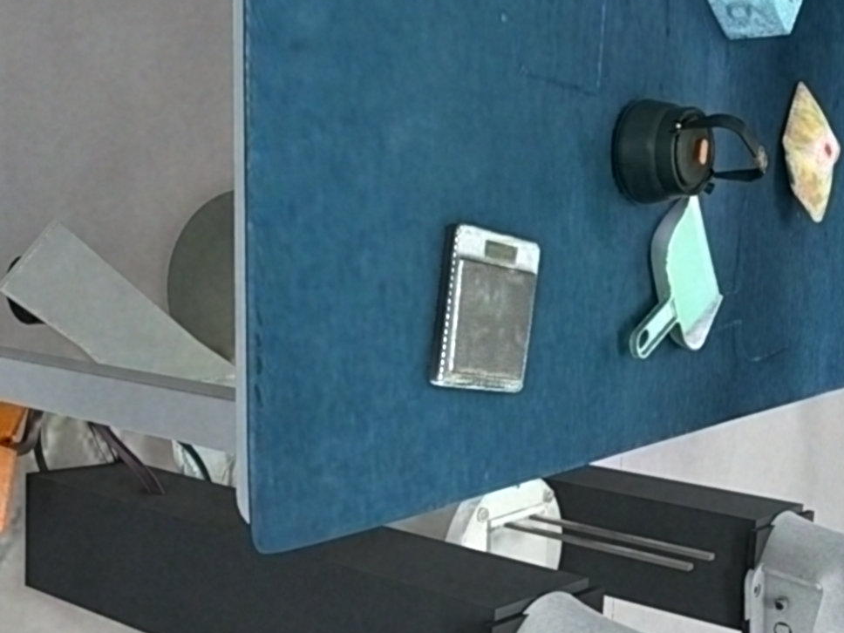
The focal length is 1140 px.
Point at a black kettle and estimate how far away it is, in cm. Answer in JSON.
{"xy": [656, 160], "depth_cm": 99.0}
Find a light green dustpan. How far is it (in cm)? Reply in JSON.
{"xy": [682, 278], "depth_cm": 114.0}
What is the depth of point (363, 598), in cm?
104.6
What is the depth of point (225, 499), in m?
1.298
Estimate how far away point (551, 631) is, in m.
0.965
